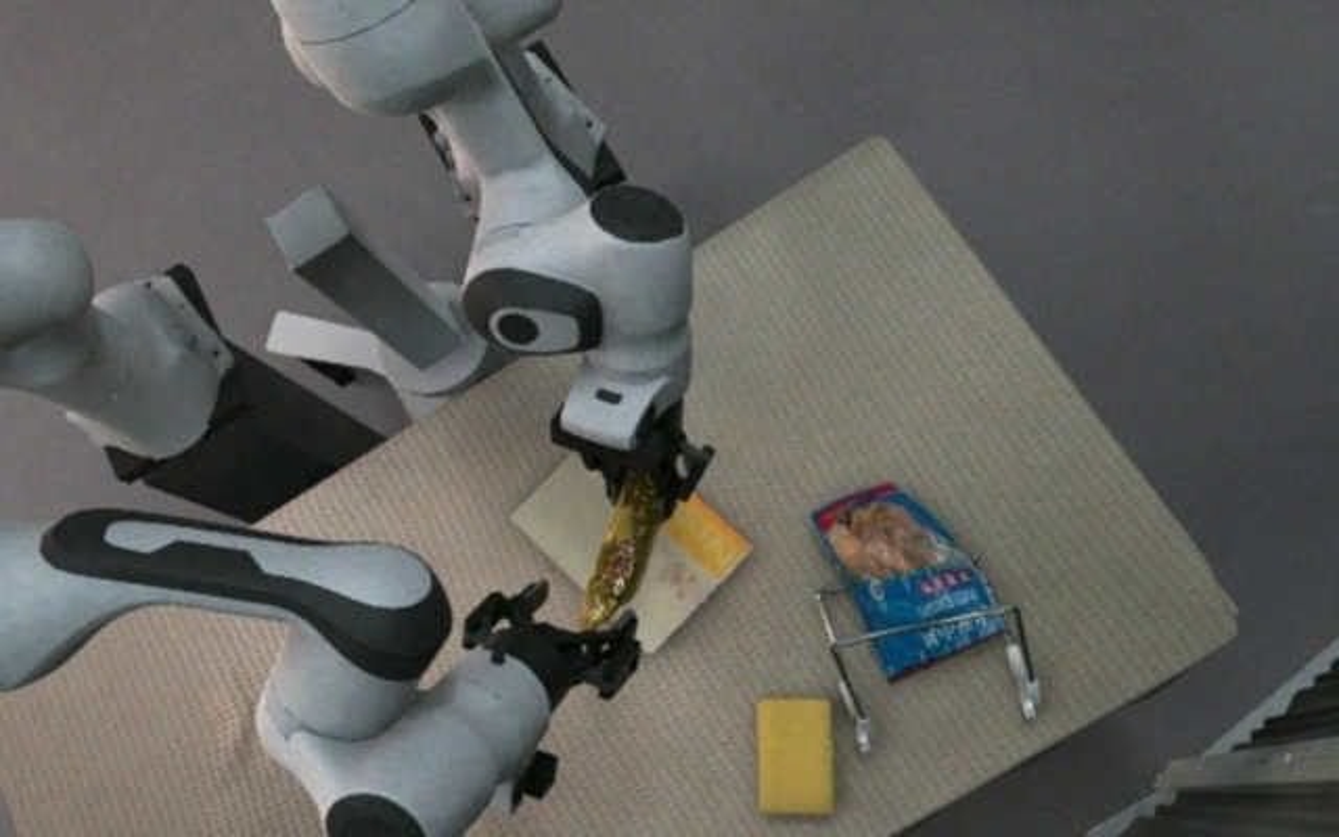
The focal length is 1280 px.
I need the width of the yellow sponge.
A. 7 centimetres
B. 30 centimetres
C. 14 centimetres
A
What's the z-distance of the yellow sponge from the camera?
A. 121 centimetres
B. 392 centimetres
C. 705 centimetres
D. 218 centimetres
A
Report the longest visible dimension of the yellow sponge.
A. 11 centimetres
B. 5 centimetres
A
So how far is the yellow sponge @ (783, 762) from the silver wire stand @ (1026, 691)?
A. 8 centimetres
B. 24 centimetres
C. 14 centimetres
B
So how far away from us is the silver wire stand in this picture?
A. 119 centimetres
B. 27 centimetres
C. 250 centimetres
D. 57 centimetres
A
